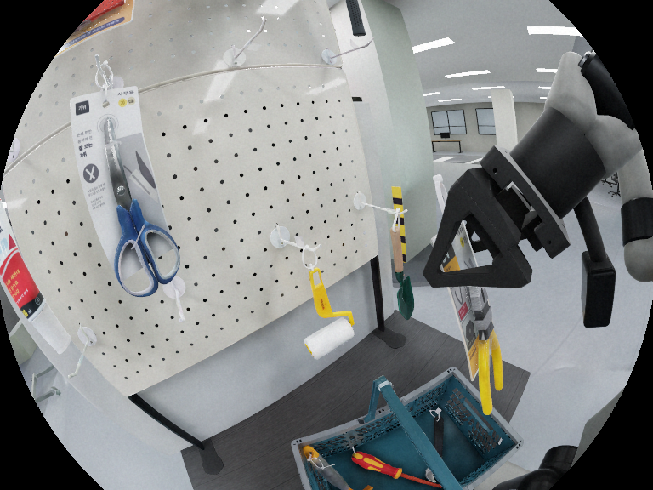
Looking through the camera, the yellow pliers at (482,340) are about 15.3 cm away.
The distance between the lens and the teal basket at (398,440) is 32.2 cm.
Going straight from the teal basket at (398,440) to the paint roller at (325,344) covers 27.6 cm.
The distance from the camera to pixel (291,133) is 31.3 cm.
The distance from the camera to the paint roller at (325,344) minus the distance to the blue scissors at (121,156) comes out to 20.1 cm.
